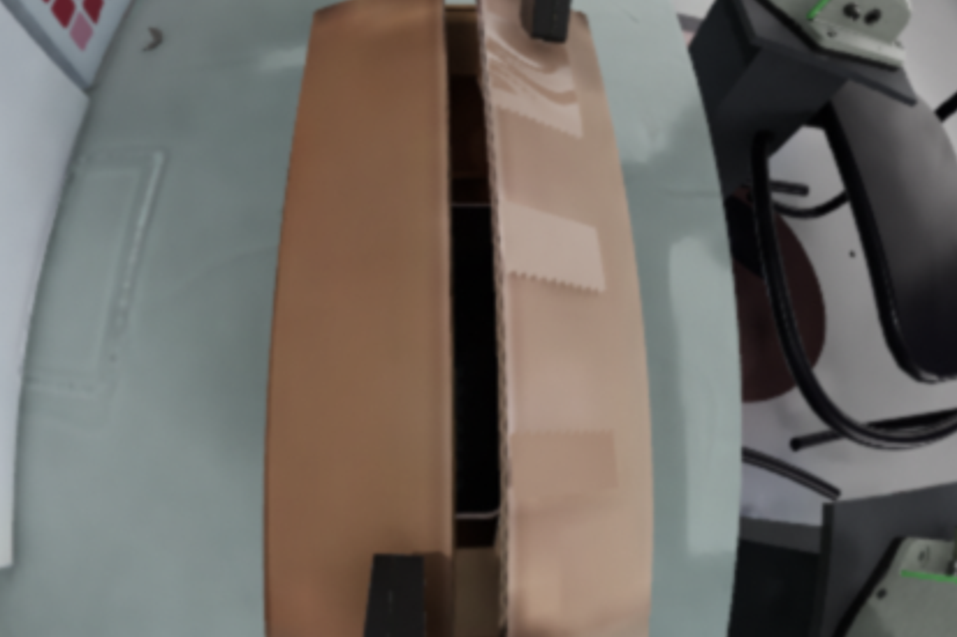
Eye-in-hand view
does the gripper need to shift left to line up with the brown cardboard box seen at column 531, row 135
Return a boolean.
false

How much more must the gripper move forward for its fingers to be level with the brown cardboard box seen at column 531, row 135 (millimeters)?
Roughly 59 millimeters.

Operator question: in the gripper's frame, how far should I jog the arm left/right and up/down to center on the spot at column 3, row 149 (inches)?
Move the gripper 10.2 inches to the left and 5.0 inches up.

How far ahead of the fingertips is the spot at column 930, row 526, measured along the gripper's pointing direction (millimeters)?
Still 106 millimeters.

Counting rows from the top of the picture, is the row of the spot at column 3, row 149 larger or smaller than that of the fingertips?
The row number is smaller for the spot at column 3, row 149.

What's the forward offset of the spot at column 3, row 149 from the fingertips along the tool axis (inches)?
Approximately 6.9 inches.

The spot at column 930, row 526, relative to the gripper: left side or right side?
I'm going with right.

